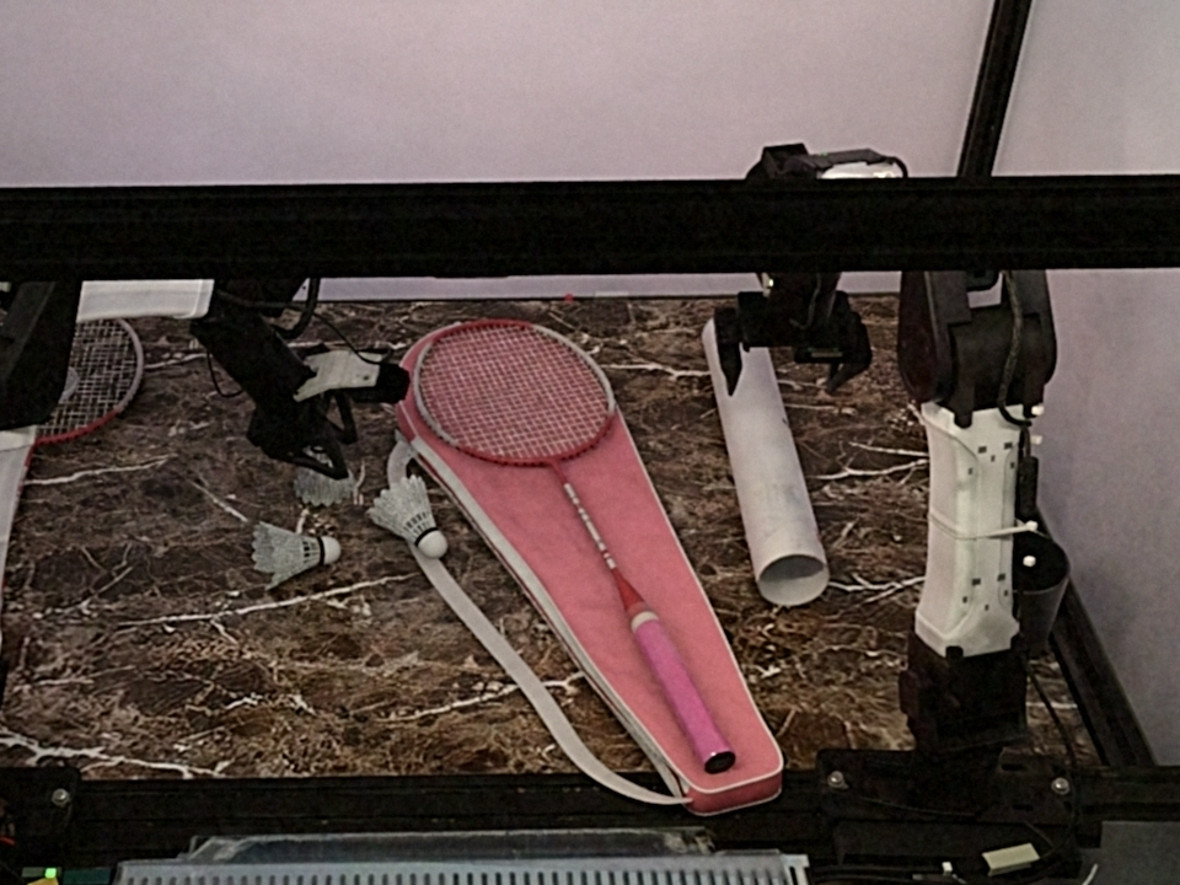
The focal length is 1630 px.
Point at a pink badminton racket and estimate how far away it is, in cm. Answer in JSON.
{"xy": [707, 754], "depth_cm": 129.5}
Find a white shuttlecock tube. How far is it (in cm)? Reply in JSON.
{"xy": [767, 471], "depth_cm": 155.3}
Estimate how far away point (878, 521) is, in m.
1.59
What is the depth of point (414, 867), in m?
1.27
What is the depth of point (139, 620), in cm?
149.3
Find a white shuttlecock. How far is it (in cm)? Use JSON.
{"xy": [435, 542], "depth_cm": 153.8}
